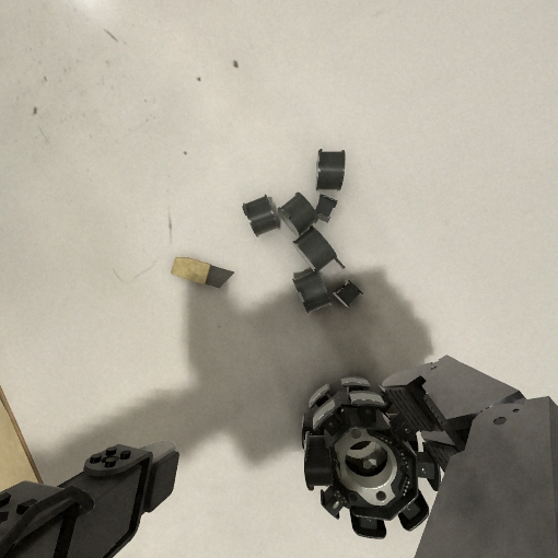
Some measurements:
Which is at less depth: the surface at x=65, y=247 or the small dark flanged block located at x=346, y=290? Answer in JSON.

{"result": "small dark flanged block located at x=346, y=290"}

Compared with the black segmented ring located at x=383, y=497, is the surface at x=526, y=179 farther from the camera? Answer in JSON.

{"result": true}

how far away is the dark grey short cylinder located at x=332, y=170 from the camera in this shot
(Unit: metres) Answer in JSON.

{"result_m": 0.192}

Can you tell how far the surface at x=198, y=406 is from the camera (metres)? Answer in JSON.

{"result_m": 0.223}

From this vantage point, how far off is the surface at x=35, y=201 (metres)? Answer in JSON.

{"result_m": 0.246}

